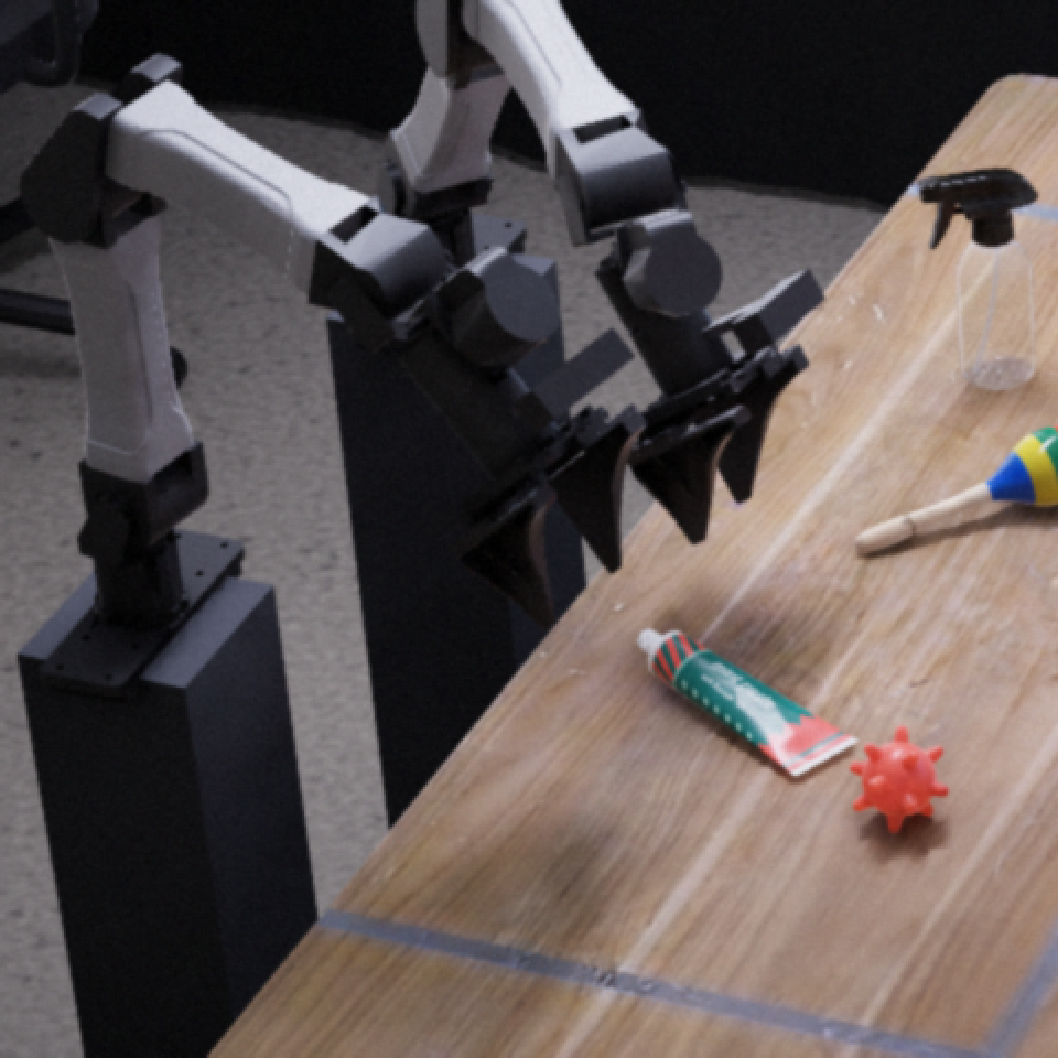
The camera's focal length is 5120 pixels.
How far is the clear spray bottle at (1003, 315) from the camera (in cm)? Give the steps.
Physical size ≈ 5.9 cm
Endpoints: (956, 315), (1033, 315)
Apparent size = 1033 − 956 = 77 px
Distance from the camera = focal length × physical size / apparent size = 5120 × 5.9 / 77 = 392.3 cm
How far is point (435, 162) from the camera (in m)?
3.983
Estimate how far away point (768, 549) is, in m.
3.794
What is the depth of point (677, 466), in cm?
364.0
